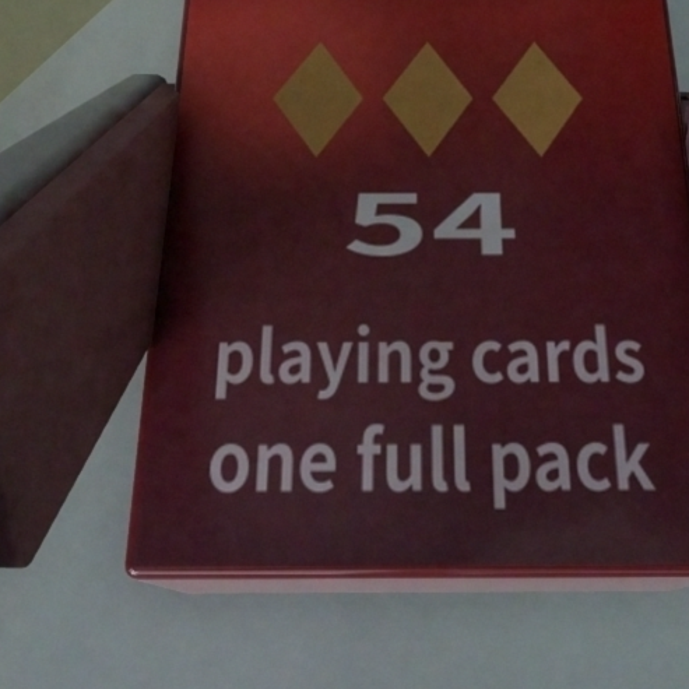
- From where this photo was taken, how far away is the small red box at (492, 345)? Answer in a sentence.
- From where the picture was taken, the small red box at (492, 345) is about 8.6 cm away.
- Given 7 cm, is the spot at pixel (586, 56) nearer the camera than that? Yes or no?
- no
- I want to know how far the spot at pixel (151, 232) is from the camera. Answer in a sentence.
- Relative to the camera, the spot at pixel (151, 232) sits at a depth of 8.7 cm.
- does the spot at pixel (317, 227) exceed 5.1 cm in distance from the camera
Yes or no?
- yes
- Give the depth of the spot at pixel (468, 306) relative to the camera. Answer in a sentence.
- In camera coordinates, the spot at pixel (468, 306) has a depth of 8.7 cm.
